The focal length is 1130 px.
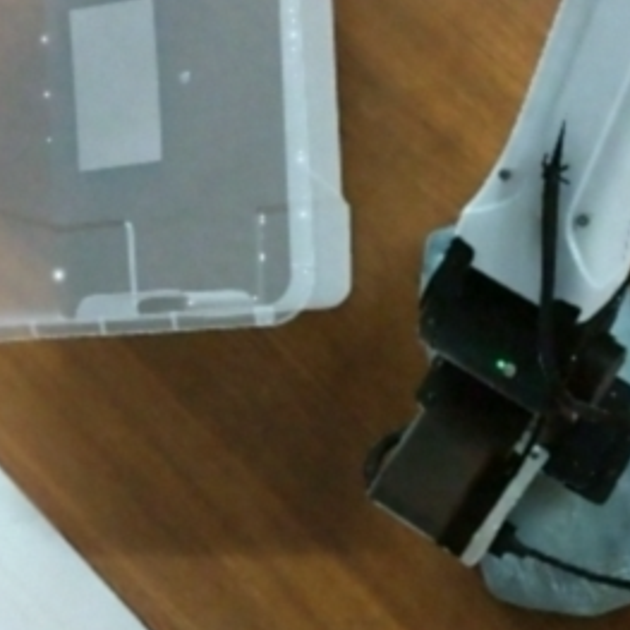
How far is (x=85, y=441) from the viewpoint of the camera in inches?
34.42

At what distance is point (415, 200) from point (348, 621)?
0.989 feet

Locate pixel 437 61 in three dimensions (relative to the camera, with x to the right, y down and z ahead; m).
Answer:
(0.085, -0.175, 0.789)

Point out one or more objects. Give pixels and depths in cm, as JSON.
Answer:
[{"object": "clear plastic container", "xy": [99, 87], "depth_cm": 87.5}]

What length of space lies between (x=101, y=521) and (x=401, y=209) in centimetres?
32.9

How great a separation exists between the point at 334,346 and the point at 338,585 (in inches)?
6.73

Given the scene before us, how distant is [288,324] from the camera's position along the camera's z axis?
32.23 inches

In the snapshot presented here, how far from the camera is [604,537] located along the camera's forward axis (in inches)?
26.66

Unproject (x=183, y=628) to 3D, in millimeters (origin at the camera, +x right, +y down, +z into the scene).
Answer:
(-98, 234, 836)

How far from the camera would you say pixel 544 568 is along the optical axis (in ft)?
2.252

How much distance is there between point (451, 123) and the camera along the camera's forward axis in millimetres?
783

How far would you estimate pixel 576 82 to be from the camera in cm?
38.3

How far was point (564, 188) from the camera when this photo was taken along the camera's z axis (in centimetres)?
40.4

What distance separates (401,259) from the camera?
2.594 feet
